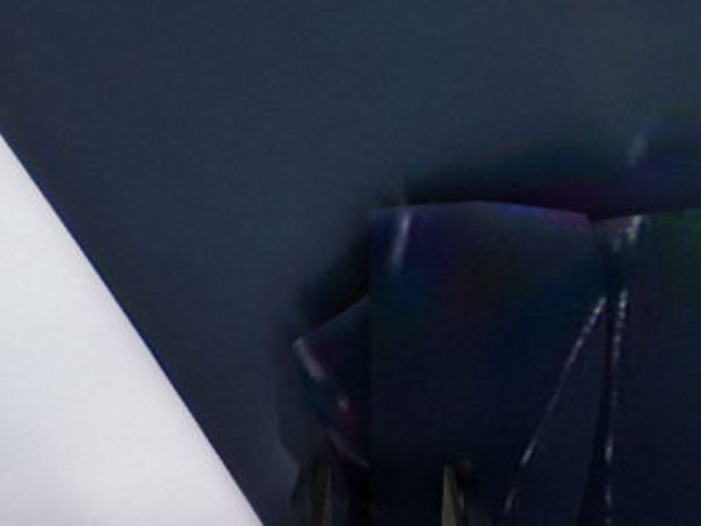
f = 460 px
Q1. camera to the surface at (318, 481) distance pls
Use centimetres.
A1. ~11.5 centimetres

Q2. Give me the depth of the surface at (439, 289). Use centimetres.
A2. ~11.9 centimetres

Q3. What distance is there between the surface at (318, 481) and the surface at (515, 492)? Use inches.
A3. ~2.7 inches

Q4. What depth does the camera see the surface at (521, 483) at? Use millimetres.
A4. ~139 millimetres

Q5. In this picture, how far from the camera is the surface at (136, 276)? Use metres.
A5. ~0.136 metres

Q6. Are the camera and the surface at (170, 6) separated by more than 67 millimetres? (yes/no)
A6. yes

